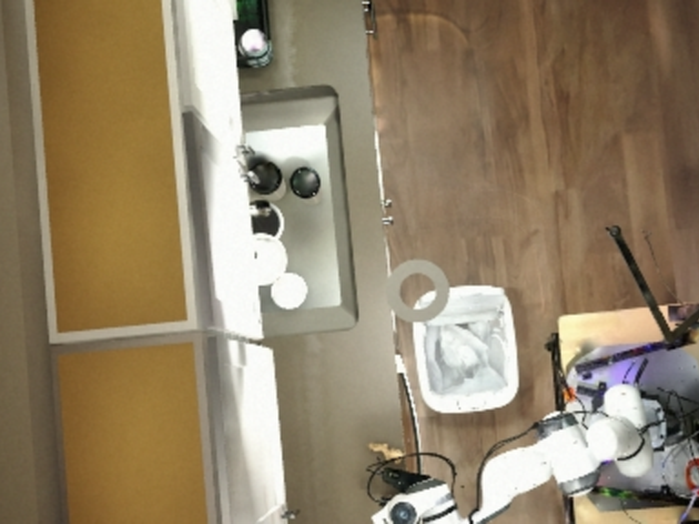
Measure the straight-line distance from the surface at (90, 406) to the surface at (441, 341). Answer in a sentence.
My estimate is 1.99 meters.
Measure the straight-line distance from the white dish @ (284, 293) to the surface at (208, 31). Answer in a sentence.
My estimate is 1.30 meters.
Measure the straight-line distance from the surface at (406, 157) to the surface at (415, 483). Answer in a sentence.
My estimate is 1.57 meters.
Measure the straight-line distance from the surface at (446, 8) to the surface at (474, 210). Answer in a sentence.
My estimate is 0.75 meters.
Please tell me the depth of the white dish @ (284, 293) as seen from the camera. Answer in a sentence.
It's 4.23 meters away.
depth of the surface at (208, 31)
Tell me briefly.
About 3.09 meters from the camera.
